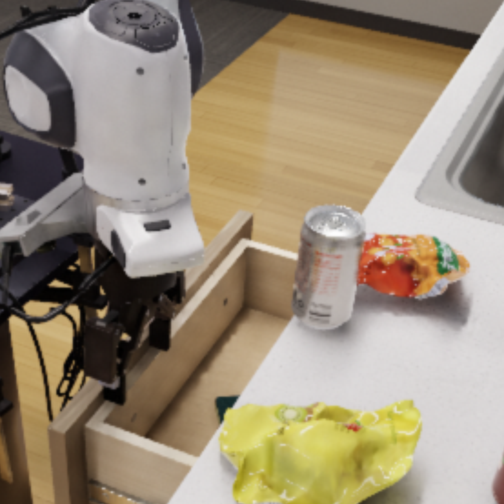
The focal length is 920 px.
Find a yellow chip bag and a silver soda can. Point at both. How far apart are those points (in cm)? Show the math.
Yellow chip bag: pixel (284, 443), depth ≈ 68.7 cm
Silver soda can: pixel (326, 250), depth ≈ 80.0 cm
Gap across the image ≈ 16.7 cm
Depth gap = 80.0 - 68.7 = 11.3 cm
Straight-line distance = √(gap across the image² + depth gap²) = √(16.7² + 11.3²) = 20.2 cm
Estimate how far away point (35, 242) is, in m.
0.769
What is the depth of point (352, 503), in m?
0.672
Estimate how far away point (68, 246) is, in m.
1.098
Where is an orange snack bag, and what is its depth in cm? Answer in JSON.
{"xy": [381, 255], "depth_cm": 88.1}
